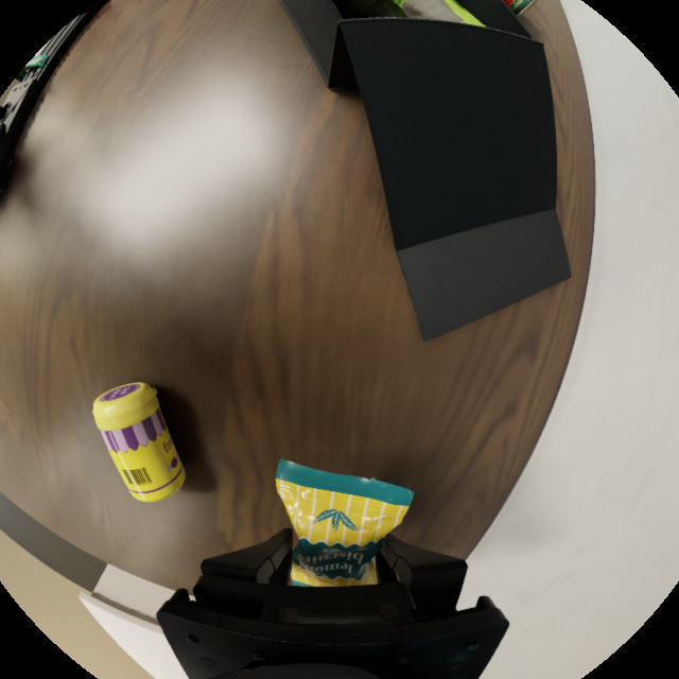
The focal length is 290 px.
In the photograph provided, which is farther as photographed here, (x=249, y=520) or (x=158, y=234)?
(x=249, y=520)

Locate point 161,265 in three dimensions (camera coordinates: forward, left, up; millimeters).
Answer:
(196, 143, 59)

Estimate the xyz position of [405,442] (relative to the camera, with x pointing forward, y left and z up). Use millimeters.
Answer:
(251, -62, -96)

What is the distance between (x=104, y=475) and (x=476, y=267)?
0.44 metres

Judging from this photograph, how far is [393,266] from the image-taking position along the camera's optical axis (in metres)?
0.22

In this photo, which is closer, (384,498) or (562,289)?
(384,498)

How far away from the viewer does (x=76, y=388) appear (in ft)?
0.66

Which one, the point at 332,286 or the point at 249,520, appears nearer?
the point at 332,286

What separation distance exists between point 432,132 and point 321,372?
20.5cm

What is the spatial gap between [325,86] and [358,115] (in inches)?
1.68

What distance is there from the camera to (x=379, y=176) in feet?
0.67

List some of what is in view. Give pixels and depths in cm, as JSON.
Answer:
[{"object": "black container box", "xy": [459, 247], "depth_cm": 22.0}, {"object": "yellow cylindrical container", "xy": [116, 419], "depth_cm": 15.7}]

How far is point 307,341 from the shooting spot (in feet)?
0.73

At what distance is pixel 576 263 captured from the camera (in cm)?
24.2

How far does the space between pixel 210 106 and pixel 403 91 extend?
0.530ft

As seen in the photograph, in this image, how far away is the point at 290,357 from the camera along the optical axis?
0.731 feet

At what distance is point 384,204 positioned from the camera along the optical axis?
8.22 inches

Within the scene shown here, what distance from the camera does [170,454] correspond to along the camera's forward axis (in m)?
0.19
